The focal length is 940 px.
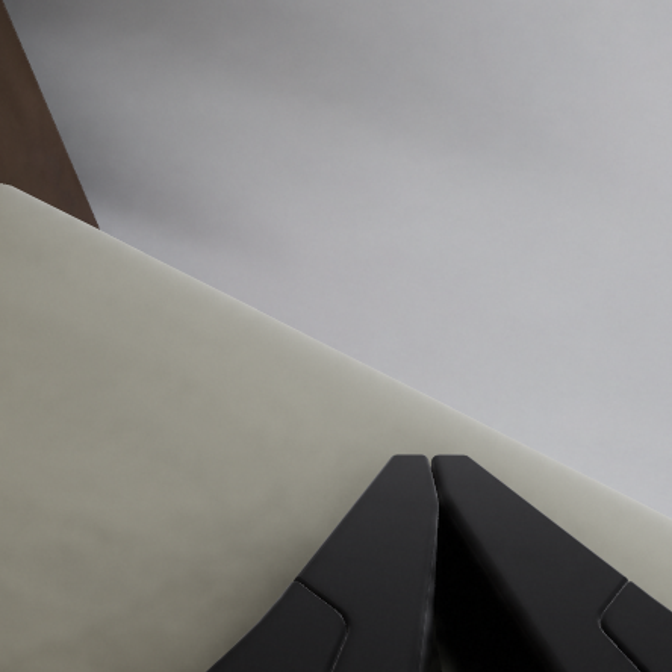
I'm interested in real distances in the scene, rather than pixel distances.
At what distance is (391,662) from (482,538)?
0.022 metres

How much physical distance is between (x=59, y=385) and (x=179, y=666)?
2.09 inches

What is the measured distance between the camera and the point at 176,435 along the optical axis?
0.130 metres

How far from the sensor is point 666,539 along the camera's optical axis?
0.128 metres

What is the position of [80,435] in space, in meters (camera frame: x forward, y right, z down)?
(0.128, -0.034, 0.013)

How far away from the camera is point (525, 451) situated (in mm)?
148

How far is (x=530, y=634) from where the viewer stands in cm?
6.6

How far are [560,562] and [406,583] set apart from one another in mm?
14

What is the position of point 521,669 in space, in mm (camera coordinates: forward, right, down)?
(68, 14, 24)

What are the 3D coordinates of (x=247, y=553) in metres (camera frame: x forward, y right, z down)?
(0.112, -0.010, 0.026)

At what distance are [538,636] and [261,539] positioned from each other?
0.176 ft

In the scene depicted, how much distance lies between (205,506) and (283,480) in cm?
1.1

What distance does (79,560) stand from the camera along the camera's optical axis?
0.109m

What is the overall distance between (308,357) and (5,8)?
0.626 feet

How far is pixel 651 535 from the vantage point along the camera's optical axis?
5.04 inches

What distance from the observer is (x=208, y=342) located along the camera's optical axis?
0.512ft

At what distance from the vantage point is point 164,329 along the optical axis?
158 millimetres

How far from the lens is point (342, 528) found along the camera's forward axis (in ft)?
0.276
